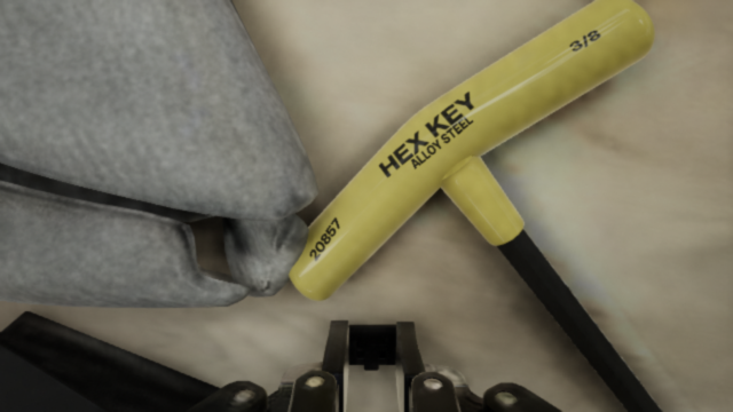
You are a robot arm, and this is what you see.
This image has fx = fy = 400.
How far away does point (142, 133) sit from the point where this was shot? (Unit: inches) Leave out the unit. 4.0
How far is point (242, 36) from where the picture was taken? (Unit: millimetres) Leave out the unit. 113
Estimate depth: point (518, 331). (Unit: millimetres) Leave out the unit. 156
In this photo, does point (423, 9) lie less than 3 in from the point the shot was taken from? no
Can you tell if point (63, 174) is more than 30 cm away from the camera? no
